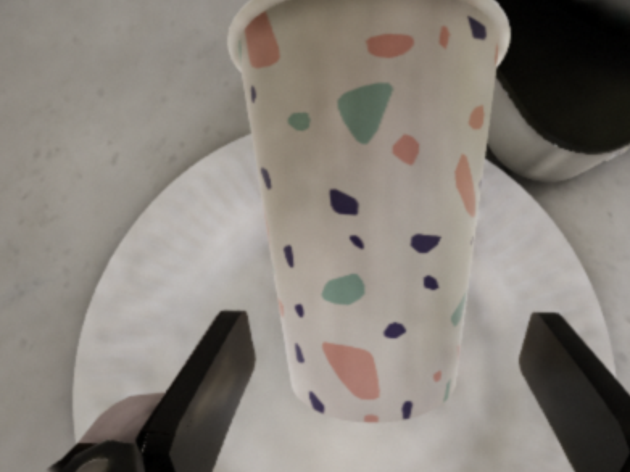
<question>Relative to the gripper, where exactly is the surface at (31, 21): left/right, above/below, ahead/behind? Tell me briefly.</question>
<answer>Should be 19.5 centimetres left, 10.1 centimetres up and 13.3 centimetres forward.</answer>
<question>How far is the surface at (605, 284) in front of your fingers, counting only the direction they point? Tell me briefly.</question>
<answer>4.9 centimetres from the fingertips.</answer>
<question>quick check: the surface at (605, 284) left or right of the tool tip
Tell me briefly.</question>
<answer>Should be right.</answer>
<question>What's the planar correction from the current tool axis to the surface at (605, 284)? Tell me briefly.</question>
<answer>Go 11.4 centimetres right and 2.1 centimetres down.</answer>
